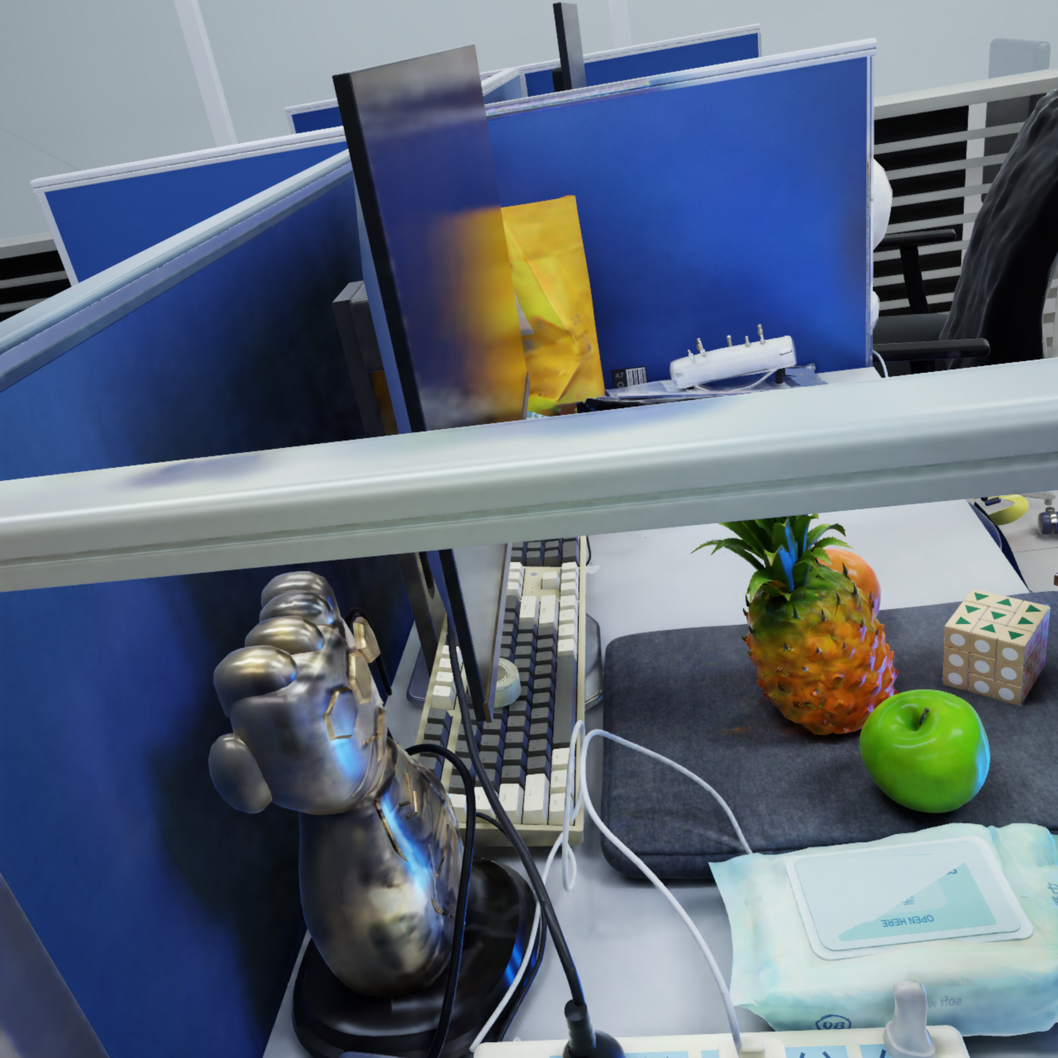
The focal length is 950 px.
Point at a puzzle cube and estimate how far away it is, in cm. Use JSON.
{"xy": [988, 656], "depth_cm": 71.1}
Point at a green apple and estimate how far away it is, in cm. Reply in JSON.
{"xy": [909, 750], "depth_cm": 61.0}
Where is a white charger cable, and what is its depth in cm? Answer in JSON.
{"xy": [734, 1022], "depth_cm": 42.4}
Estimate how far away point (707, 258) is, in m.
1.39
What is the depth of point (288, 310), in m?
0.76
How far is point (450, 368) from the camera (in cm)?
58.4
